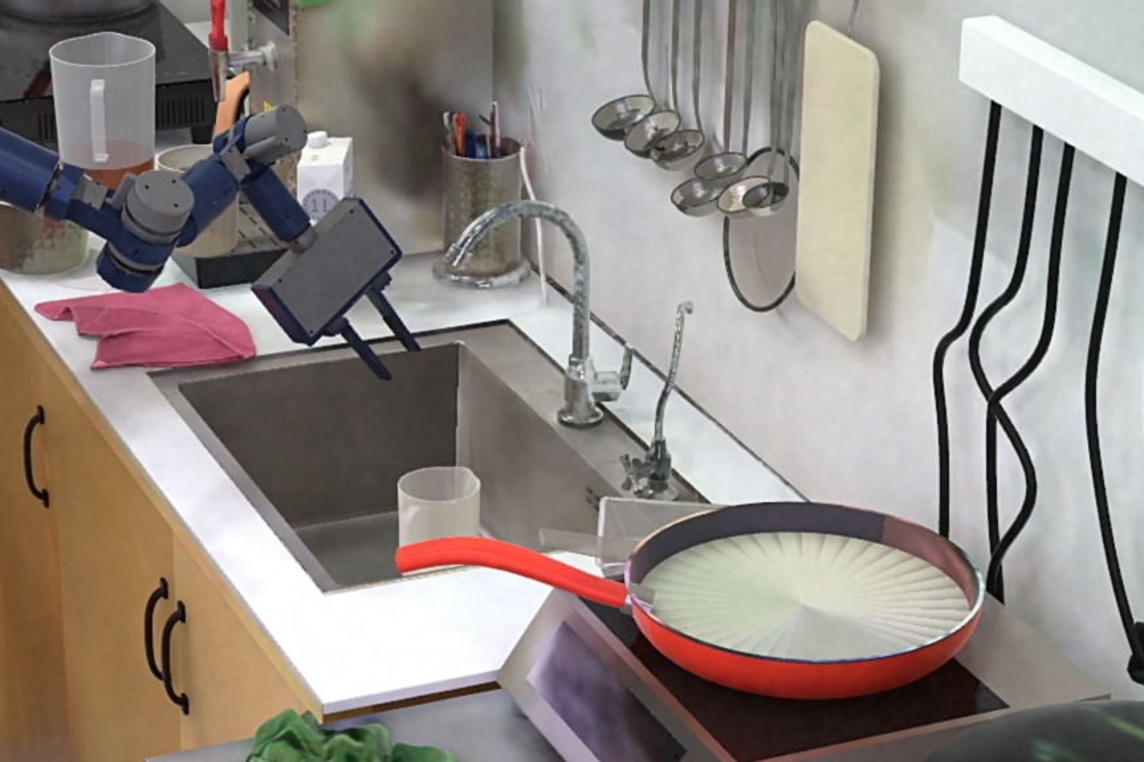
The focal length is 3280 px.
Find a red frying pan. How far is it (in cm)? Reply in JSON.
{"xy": [875, 600], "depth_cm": 297.7}
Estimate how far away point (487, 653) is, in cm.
313.8
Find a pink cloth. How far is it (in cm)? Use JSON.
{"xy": [214, 334], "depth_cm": 381.9}
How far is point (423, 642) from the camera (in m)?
3.157
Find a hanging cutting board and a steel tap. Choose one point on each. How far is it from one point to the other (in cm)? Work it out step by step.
Hanging cutting board: pixel (830, 180), depth ≈ 324.7 cm
Steel tap: pixel (585, 375), depth ≈ 362.4 cm
Offset across the image ≈ 31.5 cm
Depth offset = 362.4 − 324.7 = 37.7 cm
Total distance = √(offset across the image² + depth offset²) = √(31.5² + 37.7²) = 49.1 cm
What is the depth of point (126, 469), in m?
3.627
